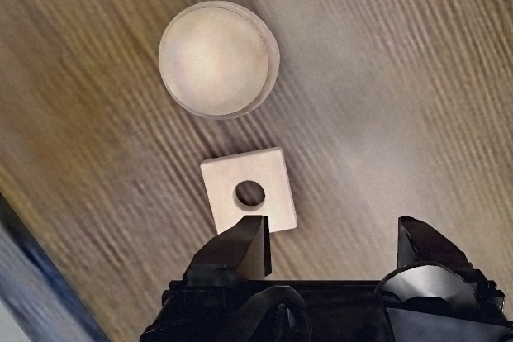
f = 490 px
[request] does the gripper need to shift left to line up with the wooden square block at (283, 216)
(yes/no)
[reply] Yes.
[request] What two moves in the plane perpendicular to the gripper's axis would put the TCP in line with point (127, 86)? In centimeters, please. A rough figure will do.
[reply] It's 10 cm to the left and 6 cm up.
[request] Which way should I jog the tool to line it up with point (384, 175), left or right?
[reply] For point (384, 175), it's right.
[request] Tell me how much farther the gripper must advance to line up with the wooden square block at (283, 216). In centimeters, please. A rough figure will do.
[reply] Around 7 cm forward.
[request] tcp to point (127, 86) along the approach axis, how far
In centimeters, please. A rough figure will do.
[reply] Around 8 cm to go.
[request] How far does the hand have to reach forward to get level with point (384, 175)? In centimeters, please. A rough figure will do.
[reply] Something like 8 cm.
